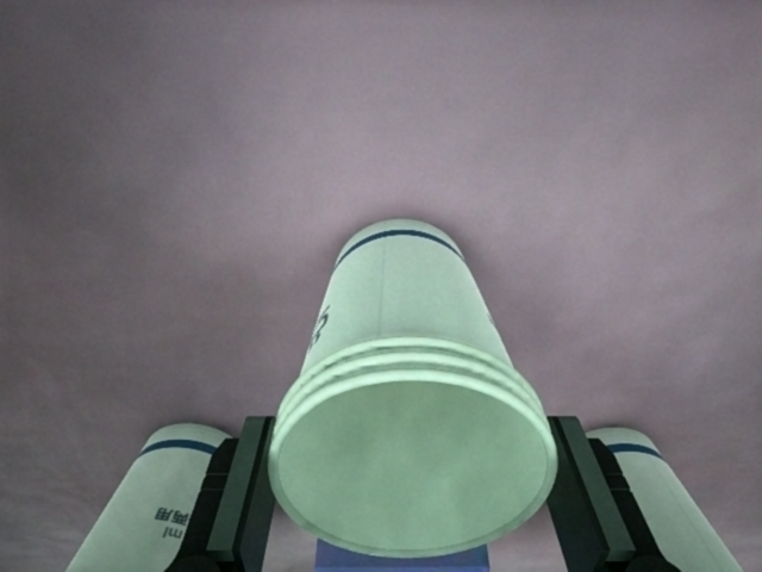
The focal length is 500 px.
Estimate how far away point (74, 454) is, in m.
0.27
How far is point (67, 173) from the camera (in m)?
0.18
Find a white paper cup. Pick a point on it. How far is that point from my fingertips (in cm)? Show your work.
Where the fingertips would meet: pixel (410, 434), depth ≈ 13.6 cm
White paper cup: pixel (366, 440), depth ≈ 17.0 cm
Forward = object depth - fingertip depth = 17.0 - 13.6 = 3.4 cm
Right of the fingertips ≈ -1.3 cm
Down from the fingertips ≈ 1.2 cm
Straight-line distance = √(forward² + right² + down²) = √(3.4² + (-1.3)² + 1.2²) = 3.8 cm
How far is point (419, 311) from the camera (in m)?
0.13
